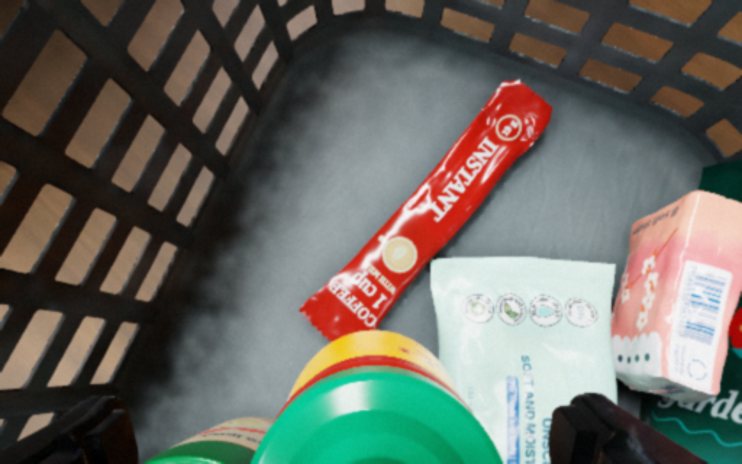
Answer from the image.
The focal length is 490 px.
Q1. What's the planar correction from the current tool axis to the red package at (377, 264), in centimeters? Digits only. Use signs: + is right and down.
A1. 0.8, 4.2

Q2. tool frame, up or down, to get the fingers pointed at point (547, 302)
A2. down

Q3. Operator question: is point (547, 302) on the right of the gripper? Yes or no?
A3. yes

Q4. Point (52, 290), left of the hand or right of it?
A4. left

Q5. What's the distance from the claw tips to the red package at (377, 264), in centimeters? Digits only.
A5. 14.0

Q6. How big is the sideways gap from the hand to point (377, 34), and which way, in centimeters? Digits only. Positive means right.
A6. 0.8

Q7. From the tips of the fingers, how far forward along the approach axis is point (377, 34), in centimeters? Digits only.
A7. 21.4

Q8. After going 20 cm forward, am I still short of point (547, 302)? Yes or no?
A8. no

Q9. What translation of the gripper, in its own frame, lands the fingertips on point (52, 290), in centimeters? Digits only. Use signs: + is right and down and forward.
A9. -9.5, 1.6, 7.0

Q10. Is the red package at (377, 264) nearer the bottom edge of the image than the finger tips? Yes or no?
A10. no

